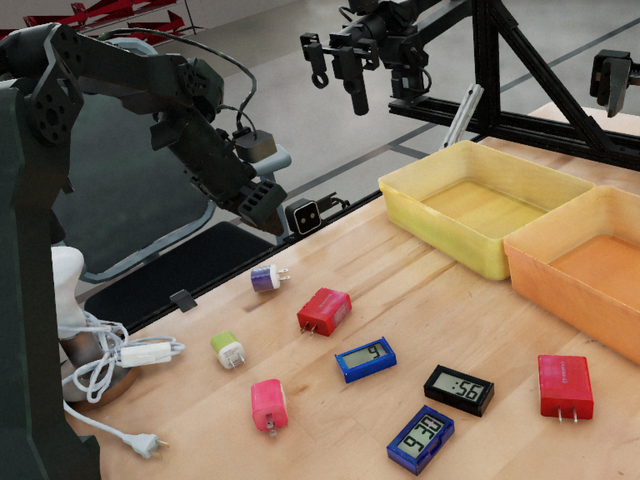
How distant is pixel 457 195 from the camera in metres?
0.896

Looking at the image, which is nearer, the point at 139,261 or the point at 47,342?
the point at 47,342

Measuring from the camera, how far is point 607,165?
34.91 inches

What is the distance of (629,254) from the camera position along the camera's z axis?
0.691m

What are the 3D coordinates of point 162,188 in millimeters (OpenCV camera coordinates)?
(-440, -143, 1561)

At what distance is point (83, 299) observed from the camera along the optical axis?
8.004 feet

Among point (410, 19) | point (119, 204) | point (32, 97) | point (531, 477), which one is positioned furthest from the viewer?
point (119, 204)

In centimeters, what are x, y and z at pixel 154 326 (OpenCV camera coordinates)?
(-22.6, 11.8, 76.5)

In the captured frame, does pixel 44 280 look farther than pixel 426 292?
No

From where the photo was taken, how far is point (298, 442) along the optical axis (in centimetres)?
55.5

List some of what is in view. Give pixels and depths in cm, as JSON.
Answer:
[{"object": "pink red adapter", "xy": [267, 408], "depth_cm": 55.8}, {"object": "yellow bin", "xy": [450, 202], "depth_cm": 88.2}, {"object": "dark blue digital timer", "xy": [427, 433], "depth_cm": 51.8}]

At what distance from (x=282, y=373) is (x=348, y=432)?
11.8 centimetres

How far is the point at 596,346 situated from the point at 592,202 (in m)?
0.214

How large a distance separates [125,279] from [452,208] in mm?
1013

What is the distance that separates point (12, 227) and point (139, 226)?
1236mm

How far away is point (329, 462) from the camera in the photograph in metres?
0.528

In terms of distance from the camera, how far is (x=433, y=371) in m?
0.577

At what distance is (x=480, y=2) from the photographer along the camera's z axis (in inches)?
37.03
